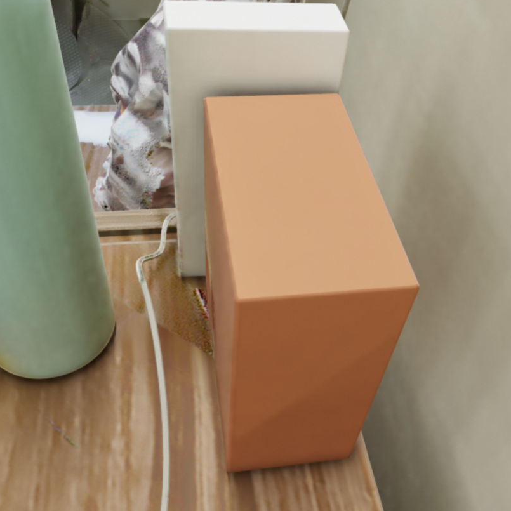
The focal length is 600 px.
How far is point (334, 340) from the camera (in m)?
0.172
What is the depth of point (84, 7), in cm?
183.0
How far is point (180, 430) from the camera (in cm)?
24.5
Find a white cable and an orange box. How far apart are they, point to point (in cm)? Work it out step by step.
White cable: at (166, 498), depth ≈ 21.4 cm
Orange box: at (303, 397), depth ≈ 19.5 cm
Difference across the image ≈ 6.3 cm
Depth difference = 21.4 - 19.5 = 1.9 cm
Distance = √(difference across the image² + depth difference²) = √(6.3² + 1.9²) = 6.6 cm
